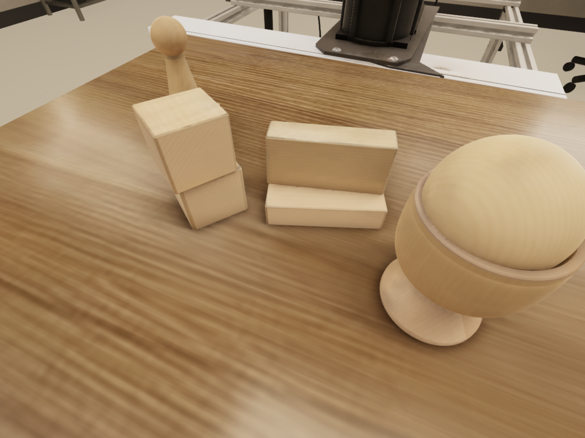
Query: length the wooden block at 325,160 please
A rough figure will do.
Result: 6 centimetres
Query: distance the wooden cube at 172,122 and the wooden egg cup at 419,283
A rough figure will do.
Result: 11 centimetres
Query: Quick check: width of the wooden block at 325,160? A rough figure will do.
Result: 3 centimetres
